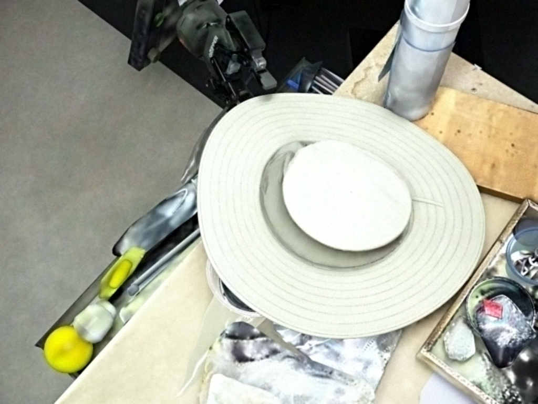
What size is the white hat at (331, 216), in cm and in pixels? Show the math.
True size ≈ 36.6 cm
Edge pixels: (196, 200), (485, 236)
Size in pixels = √((485 - 196)² + (236 - 200)²) = 291 px
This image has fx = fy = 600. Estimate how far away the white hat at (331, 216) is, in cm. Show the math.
Depth = focal length · true size / size in pixels = 600 · 36.6 / 291 = 75.5 cm
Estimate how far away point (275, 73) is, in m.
1.975
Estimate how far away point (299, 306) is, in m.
0.691
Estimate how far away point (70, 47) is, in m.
2.044
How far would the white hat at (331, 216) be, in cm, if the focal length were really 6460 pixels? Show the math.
Depth = focal length · true size / size in pixels = 6460 · 36.6 / 291 = 812.5 cm
